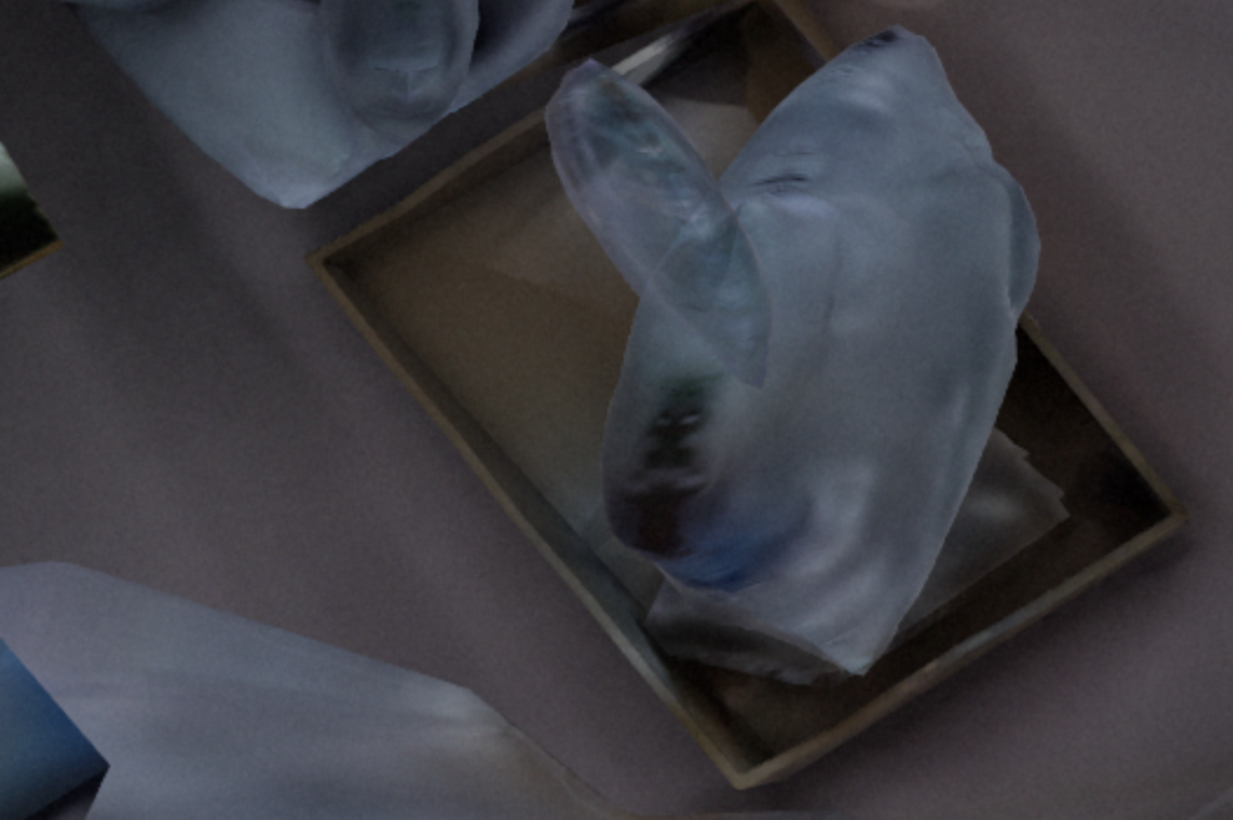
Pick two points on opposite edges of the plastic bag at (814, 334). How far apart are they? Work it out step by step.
Real size ≈ 17.5 cm
Endpoints: (780, 101), (865, 672)
Size in the image = sqrt((865 - 780)^2 + (672 - 101)^2) = 577 px
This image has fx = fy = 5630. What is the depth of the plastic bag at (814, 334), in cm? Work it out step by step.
Depth = focal length * real size / size in the image = 5630 * 17.5 / 577 = 170.8 cm
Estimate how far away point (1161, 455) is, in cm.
176.9
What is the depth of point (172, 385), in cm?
180.4
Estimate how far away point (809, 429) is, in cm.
165.1
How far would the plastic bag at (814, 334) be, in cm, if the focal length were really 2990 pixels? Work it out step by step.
Depth = focal length * real size / size in the image = 2990 * 17.5 / 577 = 90.7 cm
